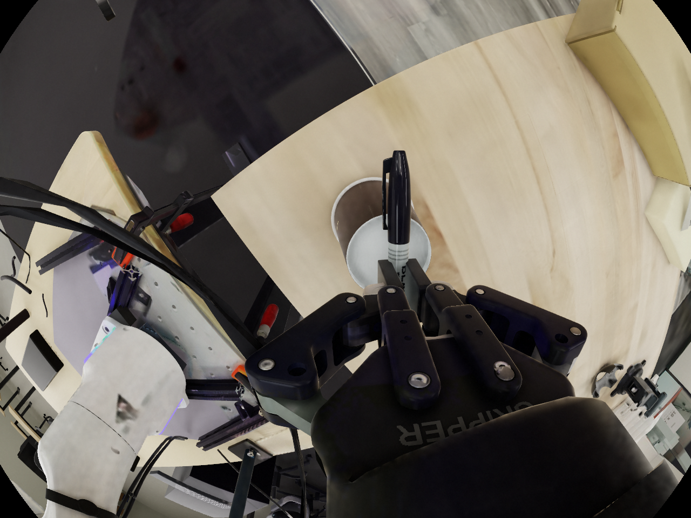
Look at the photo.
What depth would a depth sensor at the camera report for the black stand at (628,383)?
1: 87.5 cm
2: 21.7 cm
3: 43.6 cm

3

Distance of the small curved bracket at (609,369) from the lens?
1: 39.1 cm
2: 74.2 cm

1

Which is the closer of the two, the spot at (416,362) or the spot at (320,276)?
1: the spot at (416,362)
2: the spot at (320,276)

1

What depth does the camera see the spot at (481,100) at?
1: 6.2 cm
2: 3.2 cm
3: 12.2 cm
4: 23.8 cm

4

depth from camera for the spot at (72,386)
1: 110.5 cm
2: 43.6 cm
3: 175.9 cm
4: 69.4 cm

2

